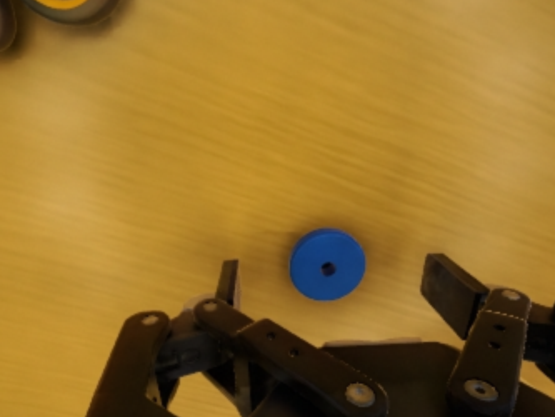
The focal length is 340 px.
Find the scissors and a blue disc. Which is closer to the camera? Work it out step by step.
Scissors: pixel (77, 14), depth: about 11.9 cm
Blue disc: pixel (304, 251), depth: about 16.1 cm
Depths: 11.9 < 16.1
Answer: scissors
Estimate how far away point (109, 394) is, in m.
0.079
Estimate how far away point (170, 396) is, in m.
0.108
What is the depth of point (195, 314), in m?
0.108
